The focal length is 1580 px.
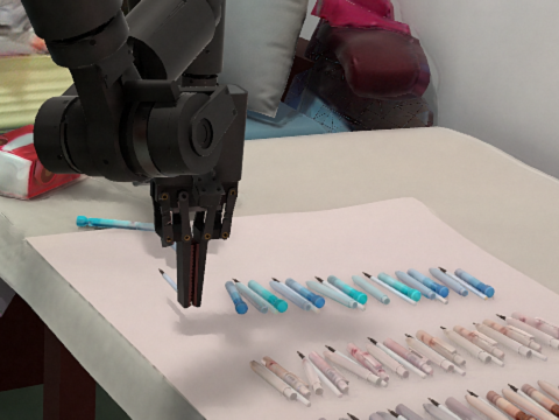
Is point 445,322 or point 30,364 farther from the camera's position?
point 30,364

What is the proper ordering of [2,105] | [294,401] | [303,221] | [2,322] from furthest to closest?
[2,322], [2,105], [303,221], [294,401]

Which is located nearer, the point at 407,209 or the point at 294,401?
the point at 294,401

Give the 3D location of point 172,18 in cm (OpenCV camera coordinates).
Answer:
(-9.5, -17.0, 140.8)

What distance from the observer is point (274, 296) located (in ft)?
5.787

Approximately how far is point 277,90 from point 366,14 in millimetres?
231

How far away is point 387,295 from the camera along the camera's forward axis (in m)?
1.823

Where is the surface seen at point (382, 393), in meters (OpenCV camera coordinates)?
(0.102, 0.181, 1.565)

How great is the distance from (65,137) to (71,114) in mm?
20

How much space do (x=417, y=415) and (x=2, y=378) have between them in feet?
3.969

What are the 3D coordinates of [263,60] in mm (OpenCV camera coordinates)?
(-25, -239, 2527)

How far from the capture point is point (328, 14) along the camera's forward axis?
2634 millimetres

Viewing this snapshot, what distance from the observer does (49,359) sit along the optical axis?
221.2 cm

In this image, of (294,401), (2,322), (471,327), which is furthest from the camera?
(2,322)

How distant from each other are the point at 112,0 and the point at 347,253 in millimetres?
795

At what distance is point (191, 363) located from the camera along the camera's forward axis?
5.271 feet

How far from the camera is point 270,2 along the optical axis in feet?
8.251

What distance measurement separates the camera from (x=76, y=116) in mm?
1287

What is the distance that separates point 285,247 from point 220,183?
1.225ft

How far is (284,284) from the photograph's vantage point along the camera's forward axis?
1838mm

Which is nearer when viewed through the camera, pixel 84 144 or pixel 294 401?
pixel 84 144

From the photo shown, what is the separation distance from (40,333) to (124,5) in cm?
57.6

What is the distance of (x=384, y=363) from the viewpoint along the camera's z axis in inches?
64.00
